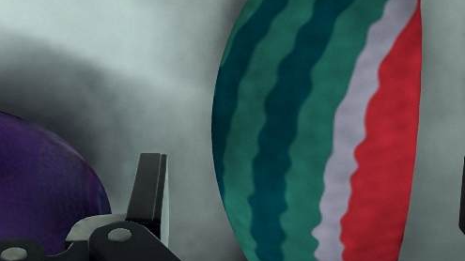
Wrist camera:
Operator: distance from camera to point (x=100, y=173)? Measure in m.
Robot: 0.209
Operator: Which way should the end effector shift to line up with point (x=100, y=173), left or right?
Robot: left
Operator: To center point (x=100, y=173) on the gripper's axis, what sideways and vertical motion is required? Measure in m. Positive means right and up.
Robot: -0.061, -0.018
